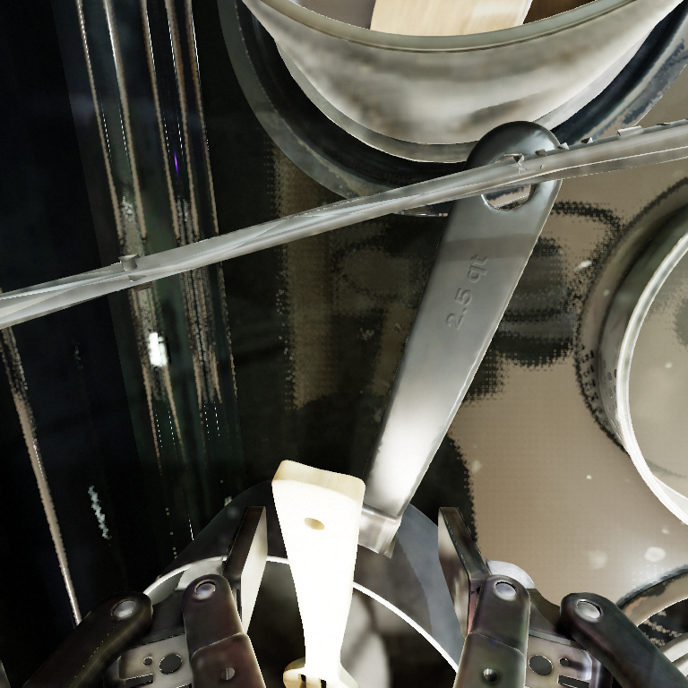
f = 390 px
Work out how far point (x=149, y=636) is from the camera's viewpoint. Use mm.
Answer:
95
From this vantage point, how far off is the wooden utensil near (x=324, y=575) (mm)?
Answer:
149
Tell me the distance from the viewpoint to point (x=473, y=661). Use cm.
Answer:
7.9
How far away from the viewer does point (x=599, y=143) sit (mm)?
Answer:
82
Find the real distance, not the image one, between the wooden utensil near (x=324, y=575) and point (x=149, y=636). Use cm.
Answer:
6.9
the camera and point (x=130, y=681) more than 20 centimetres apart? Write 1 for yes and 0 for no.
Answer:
0
